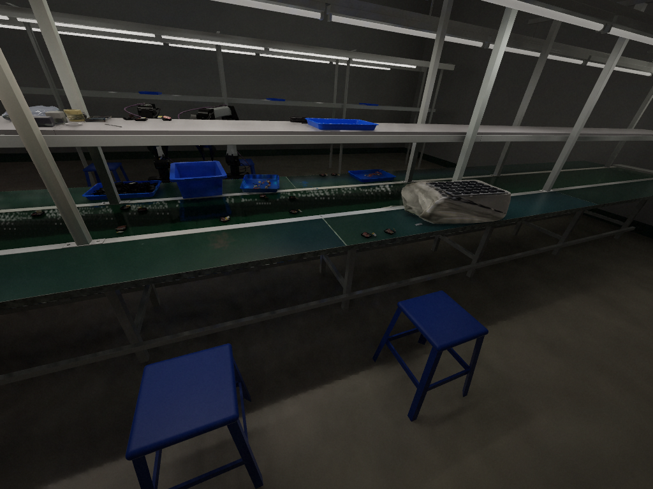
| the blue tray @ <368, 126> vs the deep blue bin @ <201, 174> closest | the blue tray |
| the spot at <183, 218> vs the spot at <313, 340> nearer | the spot at <183, 218> |
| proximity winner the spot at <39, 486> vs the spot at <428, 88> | the spot at <39, 486> |
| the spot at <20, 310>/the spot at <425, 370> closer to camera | the spot at <425, 370> |
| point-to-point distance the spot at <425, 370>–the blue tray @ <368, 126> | 1.17 m |
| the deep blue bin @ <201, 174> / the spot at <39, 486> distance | 1.61 m |
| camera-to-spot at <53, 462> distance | 1.01 m |
